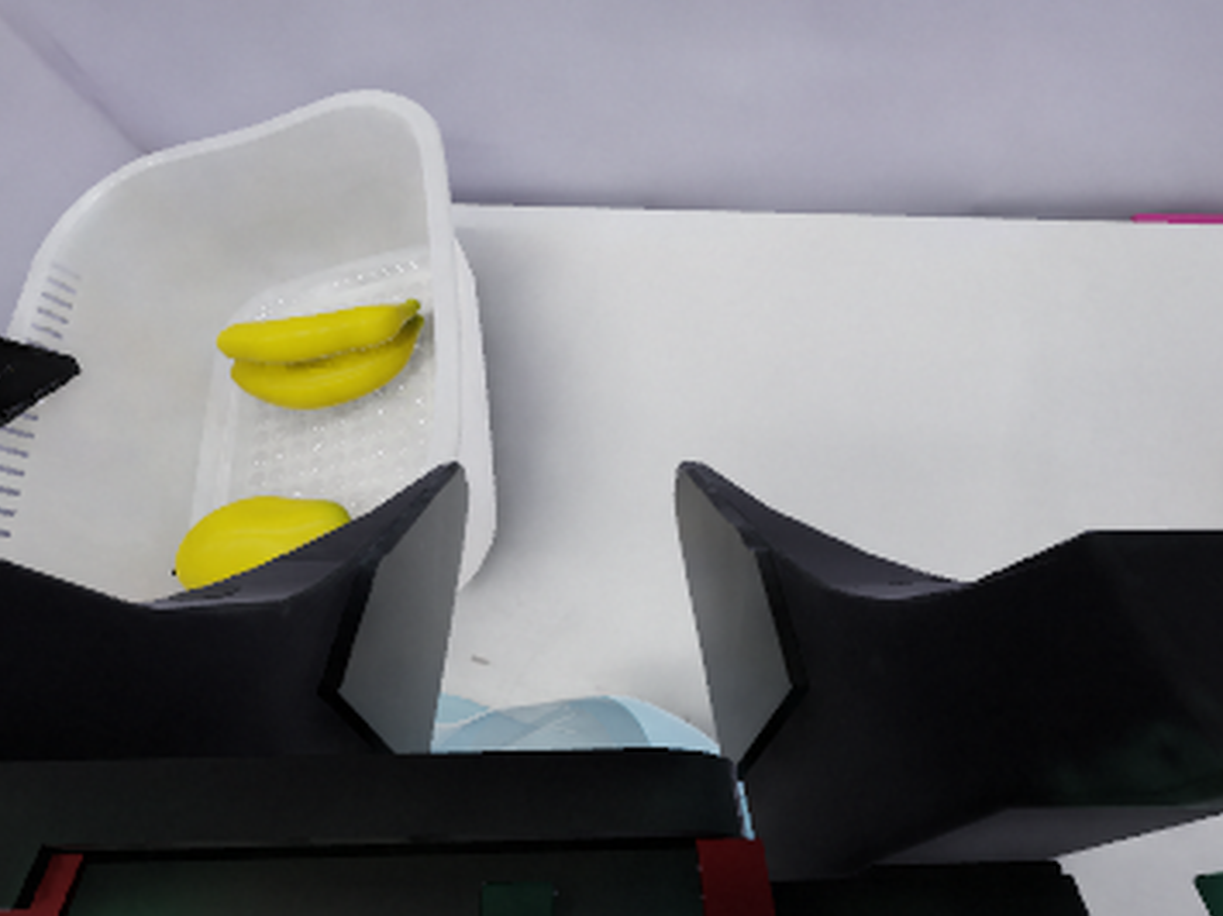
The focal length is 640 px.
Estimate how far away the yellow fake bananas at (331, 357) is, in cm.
50.7
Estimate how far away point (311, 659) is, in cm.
7.3
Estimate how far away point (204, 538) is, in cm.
39.8
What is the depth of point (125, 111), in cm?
56.4
